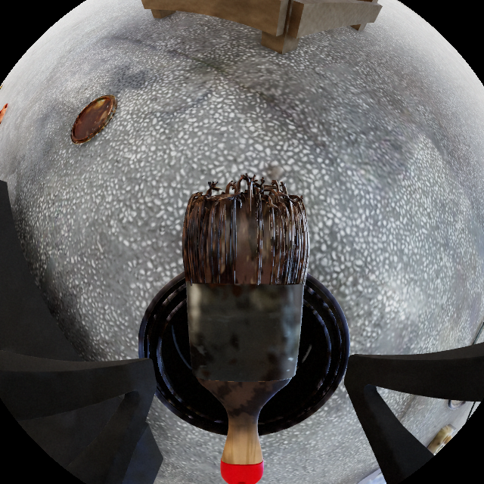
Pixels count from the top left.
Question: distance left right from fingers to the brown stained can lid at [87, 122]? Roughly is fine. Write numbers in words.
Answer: left by twenty-seven centimetres

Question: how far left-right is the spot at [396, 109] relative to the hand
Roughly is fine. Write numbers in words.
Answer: right by twenty-eight centimetres

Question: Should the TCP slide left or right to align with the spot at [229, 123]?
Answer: left

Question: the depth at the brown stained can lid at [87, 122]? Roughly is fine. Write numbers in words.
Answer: twenty-two centimetres

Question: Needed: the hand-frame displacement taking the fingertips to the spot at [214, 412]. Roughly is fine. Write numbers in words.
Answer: left by two centimetres, down by six centimetres, forward by four centimetres

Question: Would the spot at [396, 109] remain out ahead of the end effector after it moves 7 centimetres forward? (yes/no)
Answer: yes

